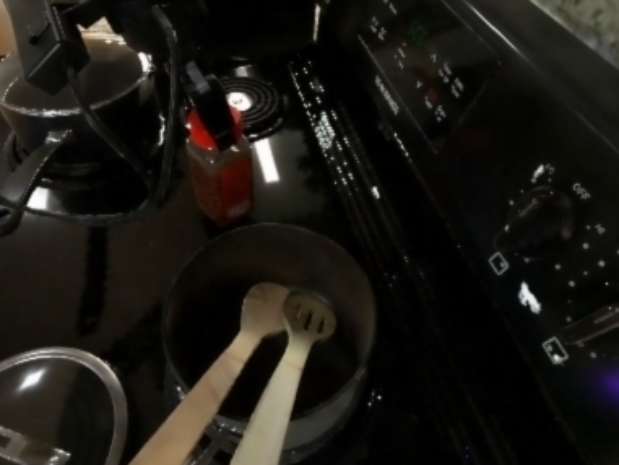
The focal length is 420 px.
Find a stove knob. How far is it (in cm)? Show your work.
Pixel: (538, 239)
Endpoints: (522, 256), (560, 188)
Apparent size = sqrt((560 - 522)^2 + (256 - 188)^2) = 78 px
Actual size ≈ 5.4 cm
Depth = focal length * actual size / apparent size = 420 * 5.4 / 78 = 29.1 cm
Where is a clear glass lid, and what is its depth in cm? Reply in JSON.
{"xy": [47, 436], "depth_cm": 35.8}
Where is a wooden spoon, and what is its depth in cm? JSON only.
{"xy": [164, 452], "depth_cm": 23.6}
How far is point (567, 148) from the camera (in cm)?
28.2
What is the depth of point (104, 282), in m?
0.495
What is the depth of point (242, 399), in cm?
40.4
